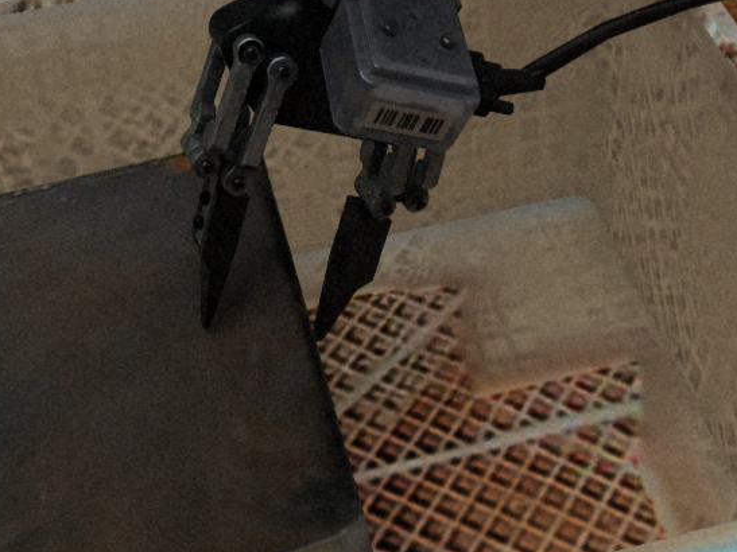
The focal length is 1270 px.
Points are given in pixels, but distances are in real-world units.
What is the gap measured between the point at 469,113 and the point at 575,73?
24.7 centimetres

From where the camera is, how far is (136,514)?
1.443ft

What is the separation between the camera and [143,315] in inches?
19.93

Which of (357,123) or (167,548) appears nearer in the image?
(357,123)

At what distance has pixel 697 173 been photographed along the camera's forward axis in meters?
0.53

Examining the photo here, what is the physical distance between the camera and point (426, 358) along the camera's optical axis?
0.61 meters

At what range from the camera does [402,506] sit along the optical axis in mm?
553

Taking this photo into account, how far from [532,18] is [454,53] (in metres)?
0.22

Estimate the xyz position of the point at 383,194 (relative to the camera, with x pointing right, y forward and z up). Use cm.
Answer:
(0.6, 47.7, 3.0)

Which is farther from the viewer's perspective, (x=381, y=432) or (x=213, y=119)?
(x=381, y=432)

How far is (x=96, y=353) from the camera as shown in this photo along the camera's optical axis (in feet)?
1.62

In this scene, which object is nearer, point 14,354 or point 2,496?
point 2,496

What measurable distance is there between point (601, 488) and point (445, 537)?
2.85 inches

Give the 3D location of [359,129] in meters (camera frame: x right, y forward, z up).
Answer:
(-0.003, 0.394, 0.045)

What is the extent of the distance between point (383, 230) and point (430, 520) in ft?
0.46

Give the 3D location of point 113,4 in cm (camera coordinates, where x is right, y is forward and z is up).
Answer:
(-10.9, 55.4, 11.6)

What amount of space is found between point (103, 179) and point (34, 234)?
0.04m

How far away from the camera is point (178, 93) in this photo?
1.932ft

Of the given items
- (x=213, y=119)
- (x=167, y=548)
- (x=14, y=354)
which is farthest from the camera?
(x=14, y=354)

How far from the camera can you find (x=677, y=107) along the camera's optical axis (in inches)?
21.36

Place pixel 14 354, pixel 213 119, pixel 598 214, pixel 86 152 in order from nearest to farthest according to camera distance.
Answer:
pixel 213 119 → pixel 14 354 → pixel 86 152 → pixel 598 214

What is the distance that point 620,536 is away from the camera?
533 millimetres

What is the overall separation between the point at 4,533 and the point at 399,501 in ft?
0.59
